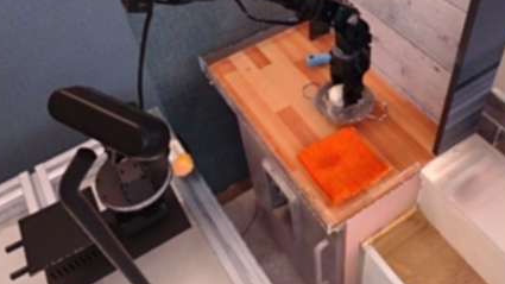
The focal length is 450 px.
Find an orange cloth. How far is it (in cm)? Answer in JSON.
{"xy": [345, 157], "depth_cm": 69.5}
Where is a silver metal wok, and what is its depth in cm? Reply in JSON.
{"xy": [320, 102], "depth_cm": 77.3}
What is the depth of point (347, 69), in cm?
68.9
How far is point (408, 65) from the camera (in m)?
0.738
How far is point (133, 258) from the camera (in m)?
0.615
